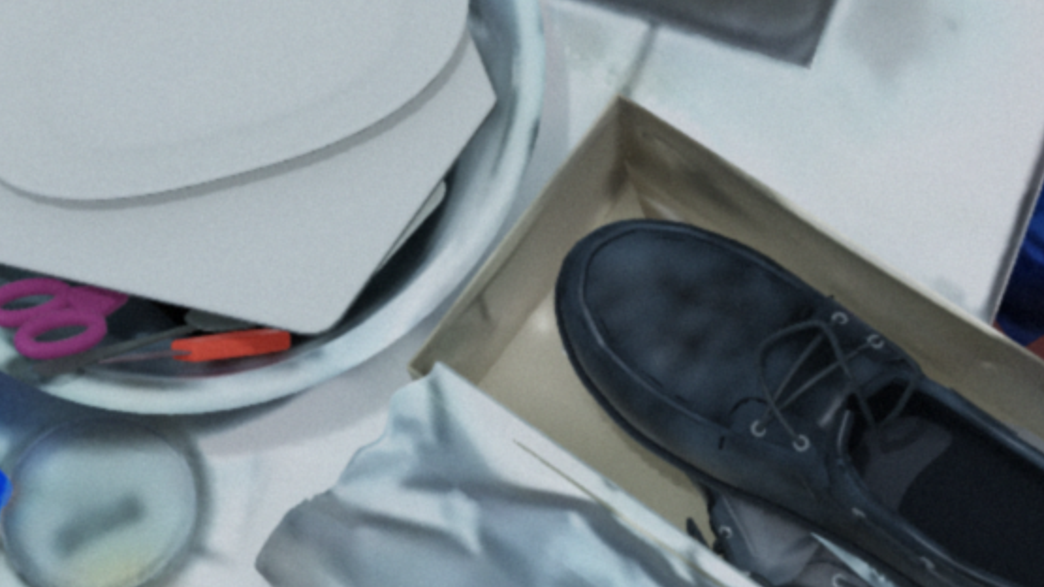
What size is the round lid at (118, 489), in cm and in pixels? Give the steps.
Real span: about 9.2 cm
Edges: (28, 580), (169, 439)
Span in pixels = sqrt((169 - 28)^2 + (580 - 439)^2) = 199 px
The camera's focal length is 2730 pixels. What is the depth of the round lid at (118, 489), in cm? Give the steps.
Distance = focal length * real span / span in pixels = 2730 * 9.2 / 199 = 126.2 cm
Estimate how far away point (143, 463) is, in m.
1.286
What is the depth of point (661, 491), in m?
1.252
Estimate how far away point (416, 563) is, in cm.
120.2
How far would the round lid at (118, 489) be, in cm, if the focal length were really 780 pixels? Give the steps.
Distance = focal length * real span / span in pixels = 780 * 9.2 / 199 = 36.1 cm
